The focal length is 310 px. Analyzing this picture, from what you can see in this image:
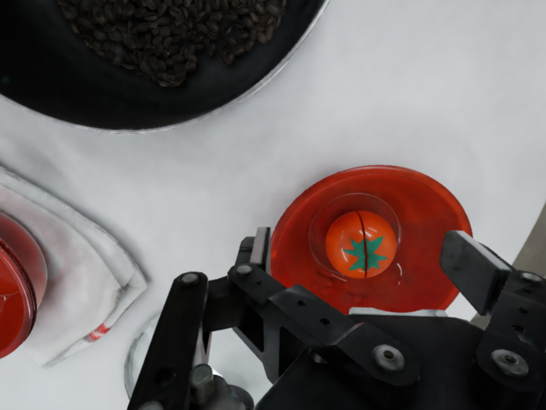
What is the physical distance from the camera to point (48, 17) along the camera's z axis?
235mm

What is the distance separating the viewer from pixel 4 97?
162 mm

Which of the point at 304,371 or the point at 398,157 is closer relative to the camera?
the point at 304,371

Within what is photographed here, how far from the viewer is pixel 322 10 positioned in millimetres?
145

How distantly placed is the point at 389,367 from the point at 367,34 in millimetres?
250

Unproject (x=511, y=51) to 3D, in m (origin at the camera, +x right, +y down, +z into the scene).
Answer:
(0.188, -0.121, 0.245)

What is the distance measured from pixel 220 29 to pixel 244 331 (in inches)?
8.91

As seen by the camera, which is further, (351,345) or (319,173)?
(319,173)

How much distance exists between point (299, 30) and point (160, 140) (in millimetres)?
146

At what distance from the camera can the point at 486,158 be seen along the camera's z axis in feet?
0.901

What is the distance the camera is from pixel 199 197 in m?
0.292

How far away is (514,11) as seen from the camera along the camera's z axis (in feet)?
0.775

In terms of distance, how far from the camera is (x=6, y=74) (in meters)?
0.179

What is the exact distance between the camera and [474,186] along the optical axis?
284 mm

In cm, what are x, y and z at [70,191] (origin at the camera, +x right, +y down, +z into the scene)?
(-19.2, -1.3, 29.3)

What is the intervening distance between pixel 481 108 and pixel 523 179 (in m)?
0.080

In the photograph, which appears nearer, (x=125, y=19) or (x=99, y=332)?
(x=125, y=19)
